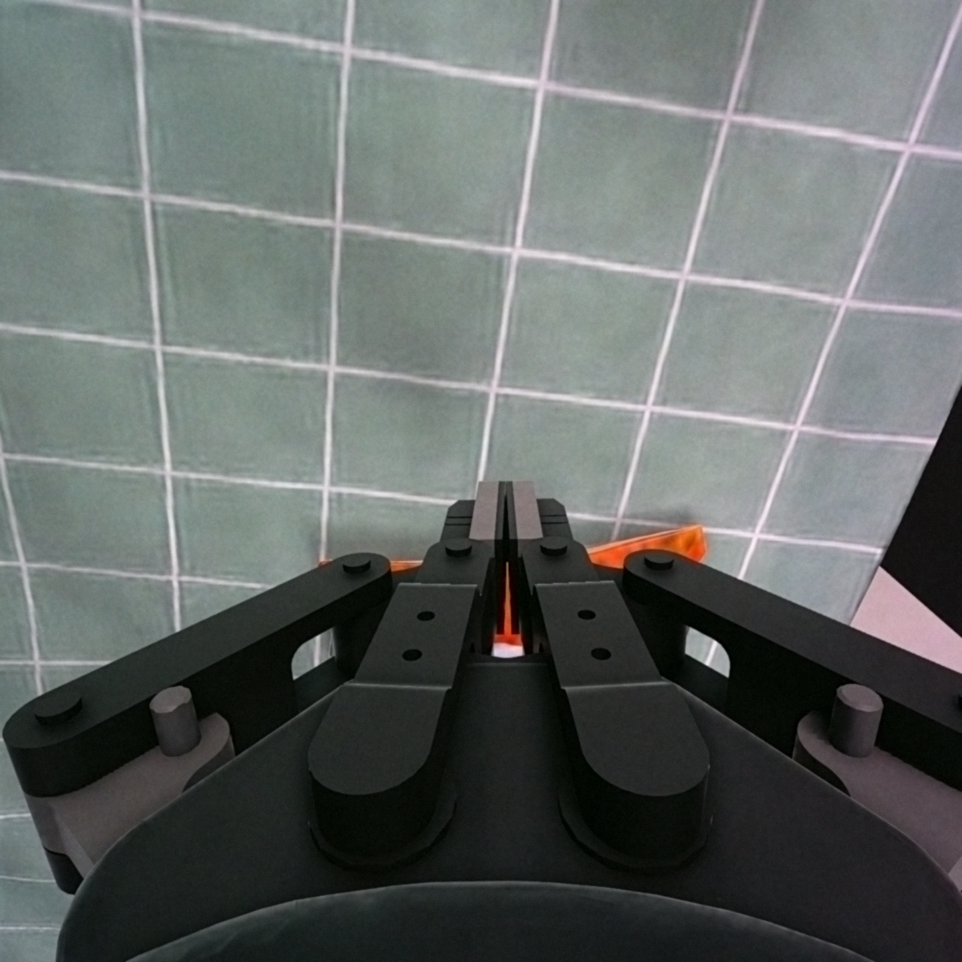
TCP vertical move in camera frame for the surface at [929, 336]: up
Vertical direction from the gripper's centerline to the surface at [867, 86] in wrist view: up
sensor-to-surface at [929, 336] distance: 18 cm
the surface at [929, 336] sideways correction: right 12 cm
